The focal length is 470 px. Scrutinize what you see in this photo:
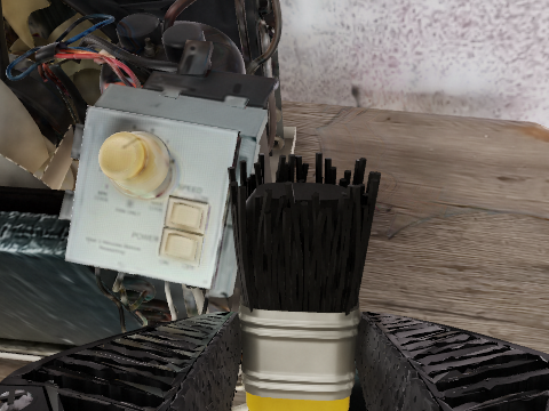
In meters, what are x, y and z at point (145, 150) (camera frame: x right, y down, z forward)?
(-0.063, -0.027, 0.233)

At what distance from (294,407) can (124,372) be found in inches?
2.21

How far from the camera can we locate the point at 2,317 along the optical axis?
1.301 feet

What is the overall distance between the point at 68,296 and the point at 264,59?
26.4cm

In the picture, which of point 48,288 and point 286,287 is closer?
point 286,287

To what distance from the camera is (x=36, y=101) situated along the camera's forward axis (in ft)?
1.430

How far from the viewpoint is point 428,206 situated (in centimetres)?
55.7

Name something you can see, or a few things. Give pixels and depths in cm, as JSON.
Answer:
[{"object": "yellow handled brush", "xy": [295, 236], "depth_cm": 8.7}]

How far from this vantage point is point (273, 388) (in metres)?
0.108

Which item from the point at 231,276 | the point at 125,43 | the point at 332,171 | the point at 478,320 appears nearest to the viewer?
the point at 332,171

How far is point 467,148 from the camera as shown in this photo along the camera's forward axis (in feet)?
1.988

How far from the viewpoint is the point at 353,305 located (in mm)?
99

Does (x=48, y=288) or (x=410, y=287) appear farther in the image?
(x=410, y=287)

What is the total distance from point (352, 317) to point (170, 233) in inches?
6.44

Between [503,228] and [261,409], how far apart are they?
1.631 ft

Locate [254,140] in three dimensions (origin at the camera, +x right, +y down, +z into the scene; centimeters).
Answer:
(-1.1, -3.5, 25.1)

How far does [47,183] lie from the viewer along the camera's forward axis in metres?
0.371

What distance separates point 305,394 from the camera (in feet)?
0.357
